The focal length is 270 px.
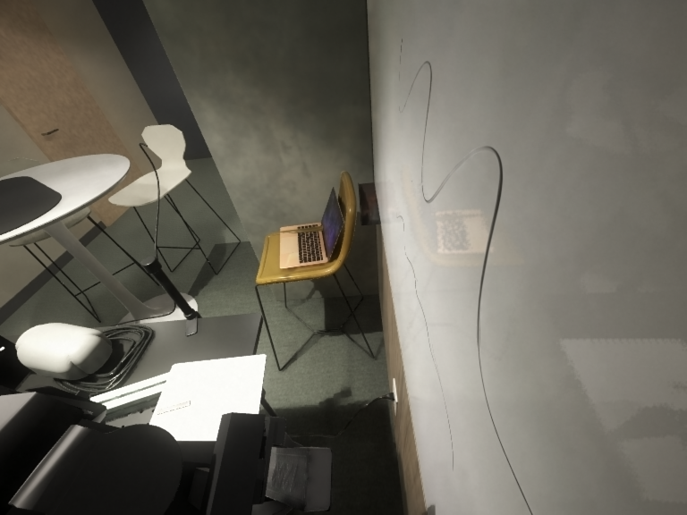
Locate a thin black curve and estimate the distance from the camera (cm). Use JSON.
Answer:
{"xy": [478, 338], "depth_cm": 17.6}

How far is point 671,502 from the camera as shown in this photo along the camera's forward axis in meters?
0.07

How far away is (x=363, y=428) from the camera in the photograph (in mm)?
1343

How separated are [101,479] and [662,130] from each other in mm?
266

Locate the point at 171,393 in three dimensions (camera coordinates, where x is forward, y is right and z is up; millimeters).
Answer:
(539, -339, -269)

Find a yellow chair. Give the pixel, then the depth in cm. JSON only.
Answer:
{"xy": [349, 202], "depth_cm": 100.9}

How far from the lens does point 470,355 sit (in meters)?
0.20

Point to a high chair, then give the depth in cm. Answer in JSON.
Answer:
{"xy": [164, 191], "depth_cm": 181.0}

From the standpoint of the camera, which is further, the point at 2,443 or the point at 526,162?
the point at 2,443

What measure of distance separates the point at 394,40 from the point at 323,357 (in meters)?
1.55

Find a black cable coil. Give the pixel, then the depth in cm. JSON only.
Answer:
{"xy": [92, 386], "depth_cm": 62.2}

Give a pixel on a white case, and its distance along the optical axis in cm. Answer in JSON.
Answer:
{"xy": [80, 350], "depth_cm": 60.3}

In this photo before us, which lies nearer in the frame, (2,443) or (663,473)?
(663,473)

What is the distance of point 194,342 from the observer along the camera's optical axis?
2.267 feet

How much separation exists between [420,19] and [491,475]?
14.54 inches

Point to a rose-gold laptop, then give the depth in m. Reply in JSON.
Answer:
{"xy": [301, 246], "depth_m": 1.251}

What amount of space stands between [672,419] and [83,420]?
290 millimetres

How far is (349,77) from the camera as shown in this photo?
3.488ft

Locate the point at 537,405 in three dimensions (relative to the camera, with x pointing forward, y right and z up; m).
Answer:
(0.117, 0.083, -0.064)

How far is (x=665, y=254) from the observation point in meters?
0.06

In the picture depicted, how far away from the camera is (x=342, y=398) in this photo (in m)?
1.46

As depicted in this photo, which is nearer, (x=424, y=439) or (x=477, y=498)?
(x=477, y=498)

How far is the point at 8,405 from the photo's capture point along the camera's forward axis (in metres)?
0.19
